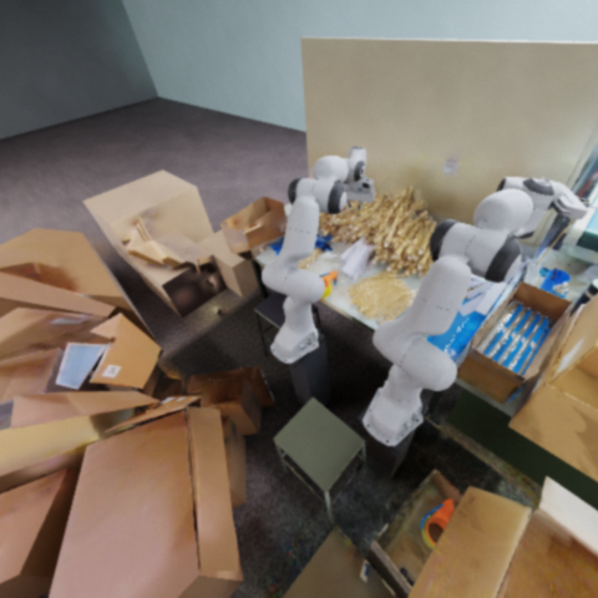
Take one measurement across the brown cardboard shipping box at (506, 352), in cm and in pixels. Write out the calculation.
Actual size ≈ 43.8 cm
Edge pixels: (483, 393), (543, 289)
Apparent size = √((543 − 483)² + (393 − 289)²) = 120 px
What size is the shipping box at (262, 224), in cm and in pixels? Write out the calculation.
Actual size ≈ 40.3 cm
Edge pixels: (228, 246), (285, 211)
Apparent size = √((285 − 228)² + (246 − 211)²) = 67 px
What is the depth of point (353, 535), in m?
1.376
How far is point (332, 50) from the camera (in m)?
1.650
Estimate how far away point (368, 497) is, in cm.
147.1
